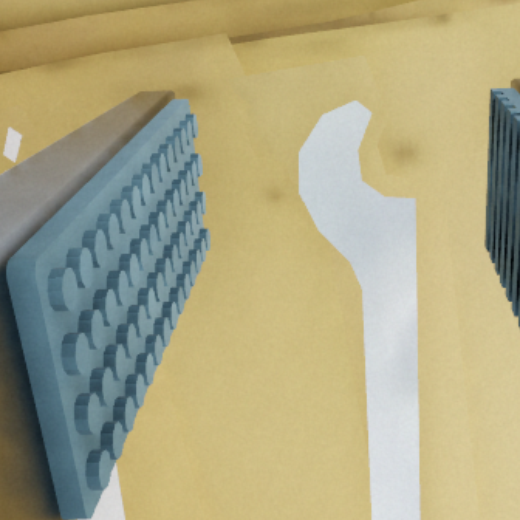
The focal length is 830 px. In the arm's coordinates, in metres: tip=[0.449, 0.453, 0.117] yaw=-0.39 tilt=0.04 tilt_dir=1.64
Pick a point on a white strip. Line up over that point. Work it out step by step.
White strip: pixel (392, 389)
Going straight down, the gripper lands at: (351, 114)
Gap right in the picture: about 0.007 m
Gap up in the picture: about -0.059 m
Picture right, in the arm's axes = (cos(yaw), sin(yaw)) = (cos(-0.39), sin(-0.39)) = (0.925, -0.380)
Picture up, in the arm's axes = (-sin(yaw), cos(yaw)) = (0.380, 0.925)
Move = gap right * picture right + gap up * picture up = 0.007 * (0.925, -0.380) + (-0.059) * (0.380, 0.925) = (-0.016, -0.057) m
Goal = tip + move = (0.449, 0.453) + (-0.016, -0.057) = (0.433, 0.396) m
Length of the move = sqrt((-0.016)^2 + (-0.057)^2) = 0.059 m
Lined up already (within 0.02 m)? 0.059 >= 0.02, so no
